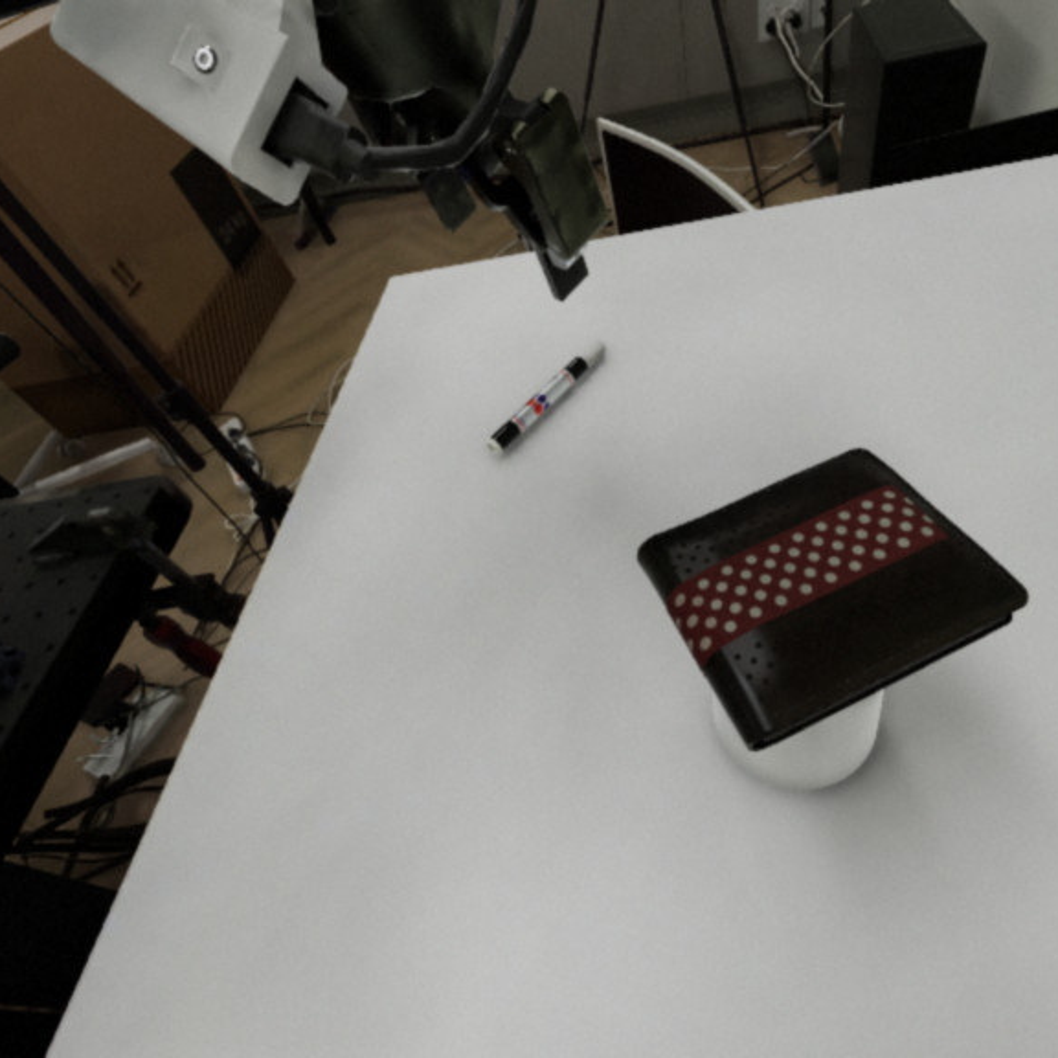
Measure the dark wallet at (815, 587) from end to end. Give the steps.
True size ≈ 10.7 cm
Opposite edges: (690, 652), (947, 519)
Size in pixels = sqrt((947 - 690)^2 + (652 - 519)^2) = 289 px
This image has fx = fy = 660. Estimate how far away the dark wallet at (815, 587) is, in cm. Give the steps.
Distance from the camera = focal length * true size / size in pixels = 660 * 10.7 / 289 = 24.4 cm
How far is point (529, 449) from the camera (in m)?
0.535
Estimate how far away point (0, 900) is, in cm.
45.4
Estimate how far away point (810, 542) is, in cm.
24.0
